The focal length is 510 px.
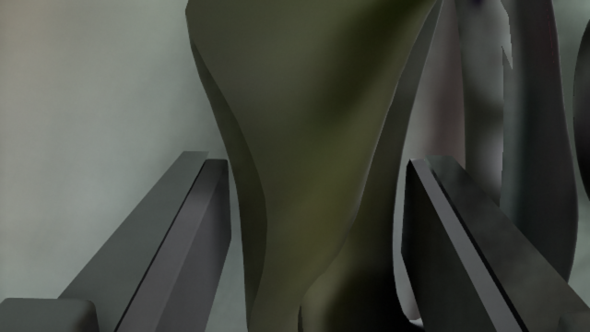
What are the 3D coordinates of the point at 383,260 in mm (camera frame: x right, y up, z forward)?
(13, -14, 73)

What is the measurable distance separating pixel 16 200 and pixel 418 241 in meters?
0.08

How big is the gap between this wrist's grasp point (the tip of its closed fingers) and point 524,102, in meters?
0.04

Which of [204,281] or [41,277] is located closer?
[204,281]

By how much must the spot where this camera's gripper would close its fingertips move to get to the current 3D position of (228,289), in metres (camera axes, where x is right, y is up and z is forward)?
(-0.017, -0.020, 0.026)

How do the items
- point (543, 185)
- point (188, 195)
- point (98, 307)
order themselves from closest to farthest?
point (98, 307)
point (188, 195)
point (543, 185)

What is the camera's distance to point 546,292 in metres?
0.04

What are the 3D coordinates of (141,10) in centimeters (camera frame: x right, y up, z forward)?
(-2.9, 3.0, 9.7)

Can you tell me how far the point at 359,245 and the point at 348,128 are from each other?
19 mm

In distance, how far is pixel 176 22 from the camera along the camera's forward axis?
98 millimetres

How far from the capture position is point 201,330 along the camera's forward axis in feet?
0.20

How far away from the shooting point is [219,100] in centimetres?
6.0

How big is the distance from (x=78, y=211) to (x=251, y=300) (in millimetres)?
51

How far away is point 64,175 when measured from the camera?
0.10m

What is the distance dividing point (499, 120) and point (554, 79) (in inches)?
0.51

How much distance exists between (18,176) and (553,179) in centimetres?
9.8

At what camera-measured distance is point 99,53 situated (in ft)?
0.32

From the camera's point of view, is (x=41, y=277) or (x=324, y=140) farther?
(x=41, y=277)

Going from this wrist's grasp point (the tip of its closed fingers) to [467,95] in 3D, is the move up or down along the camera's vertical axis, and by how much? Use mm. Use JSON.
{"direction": "up", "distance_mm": 18}

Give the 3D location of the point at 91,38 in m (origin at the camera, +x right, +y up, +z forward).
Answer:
(-0.039, 0.024, 0.096)

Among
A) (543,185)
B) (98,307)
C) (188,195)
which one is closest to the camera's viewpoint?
(98,307)

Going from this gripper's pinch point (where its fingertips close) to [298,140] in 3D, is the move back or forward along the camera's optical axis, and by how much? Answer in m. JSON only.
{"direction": "back", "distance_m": 0.020}

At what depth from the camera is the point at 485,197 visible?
0.06 meters

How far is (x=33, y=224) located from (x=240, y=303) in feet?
0.14

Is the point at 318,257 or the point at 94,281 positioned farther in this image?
the point at 318,257

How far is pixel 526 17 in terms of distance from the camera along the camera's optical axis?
3.28 inches

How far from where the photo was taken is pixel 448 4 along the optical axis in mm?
104
